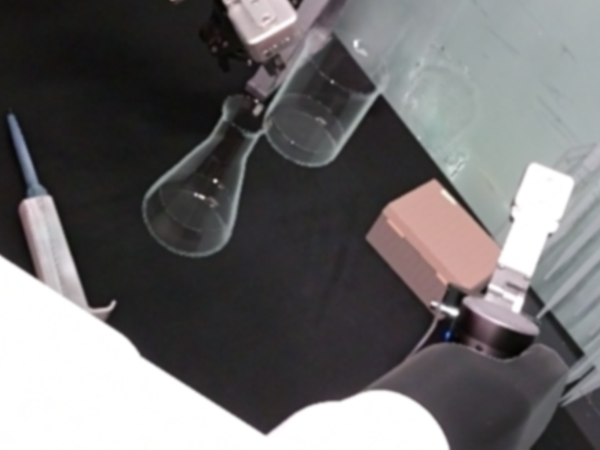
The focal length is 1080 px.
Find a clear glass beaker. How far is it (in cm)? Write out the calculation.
Position in the image: (321, 110)
Endpoints: (279, 152), (363, 40)
Size in the image = sqrt((363 - 279)^2 + (152 - 40)^2) = 140 px
Physical size ≈ 14.5 cm
Depth = focal length * physical size / size in the image = 1080 * 14.5 / 140 = 111.9 cm
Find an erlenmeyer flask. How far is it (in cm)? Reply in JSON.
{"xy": [212, 179], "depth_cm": 93.1}
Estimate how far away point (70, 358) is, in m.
0.335
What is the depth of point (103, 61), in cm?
110.2
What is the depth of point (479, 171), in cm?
119.7
